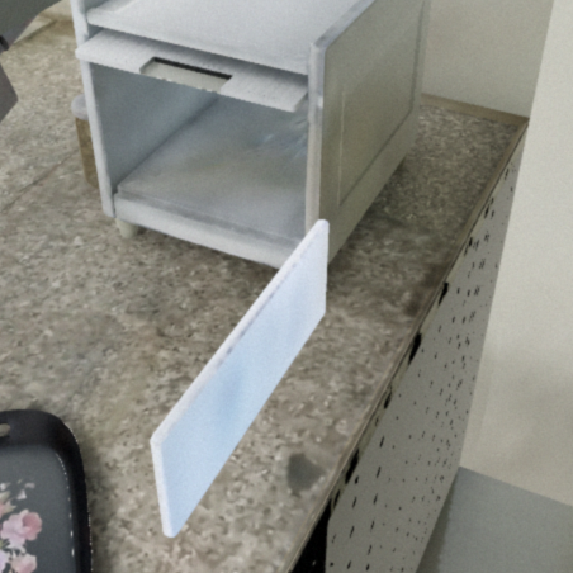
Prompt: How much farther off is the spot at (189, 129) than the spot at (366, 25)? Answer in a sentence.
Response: Relative to the camera, the spot at (189, 129) is deeper than the spot at (366, 25) by 277 millimetres.

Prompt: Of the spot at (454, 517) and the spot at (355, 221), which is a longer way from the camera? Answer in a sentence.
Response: Of the spot at (454, 517) and the spot at (355, 221), the one farther from the camera is the spot at (454, 517).

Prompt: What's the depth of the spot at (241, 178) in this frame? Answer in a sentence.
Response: Looking through the camera, the spot at (241, 178) is about 1136 millimetres away.

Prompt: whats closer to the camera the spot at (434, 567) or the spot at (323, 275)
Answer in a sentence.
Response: Of the spot at (434, 567) and the spot at (323, 275), the lower depth value goes to the spot at (323, 275).

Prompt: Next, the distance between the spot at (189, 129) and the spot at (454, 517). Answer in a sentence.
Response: Between the spot at (189, 129) and the spot at (454, 517), the distance is 1074 millimetres.

